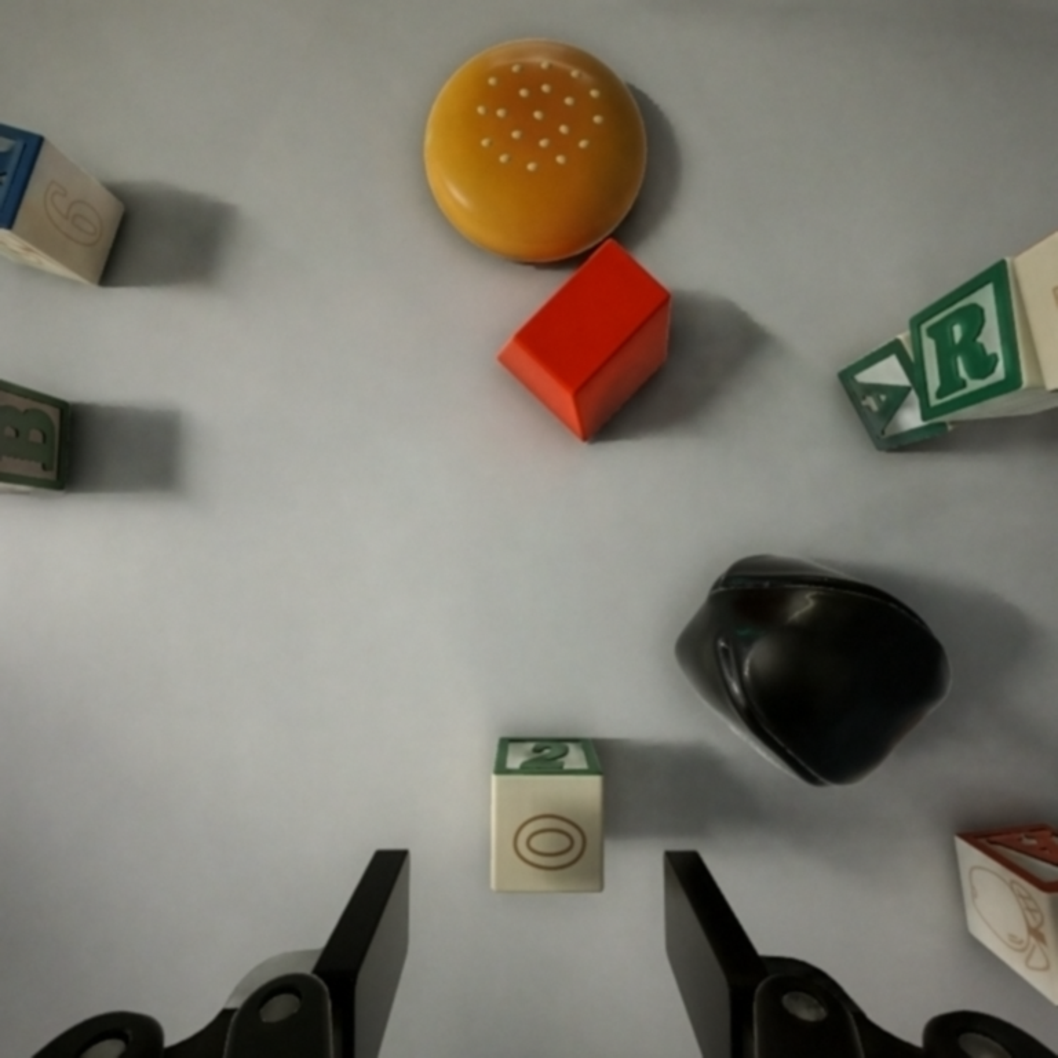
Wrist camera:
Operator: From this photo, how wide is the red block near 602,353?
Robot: 0.048 m
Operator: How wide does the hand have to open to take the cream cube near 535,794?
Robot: 0.029 m
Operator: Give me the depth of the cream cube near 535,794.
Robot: 0.139 m
